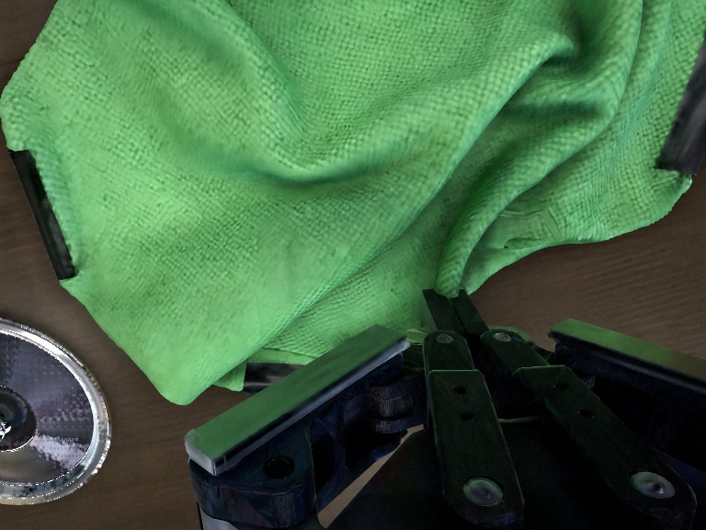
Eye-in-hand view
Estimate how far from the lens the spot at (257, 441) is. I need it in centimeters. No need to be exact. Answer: 9
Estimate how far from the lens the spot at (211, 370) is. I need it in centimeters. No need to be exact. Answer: 18
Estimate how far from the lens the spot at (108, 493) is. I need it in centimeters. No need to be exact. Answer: 22
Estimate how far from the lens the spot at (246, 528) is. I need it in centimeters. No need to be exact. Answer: 8
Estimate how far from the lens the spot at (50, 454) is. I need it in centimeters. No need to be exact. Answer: 21
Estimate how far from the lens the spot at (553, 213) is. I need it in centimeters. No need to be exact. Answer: 17
